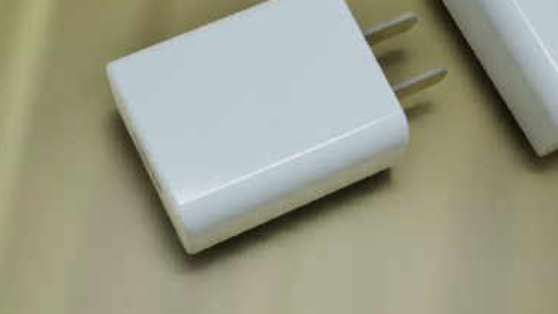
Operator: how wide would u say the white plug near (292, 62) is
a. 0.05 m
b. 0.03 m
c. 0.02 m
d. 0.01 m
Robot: a. 0.05 m
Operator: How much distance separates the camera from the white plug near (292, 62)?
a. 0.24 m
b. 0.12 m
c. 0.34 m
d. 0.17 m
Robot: d. 0.17 m
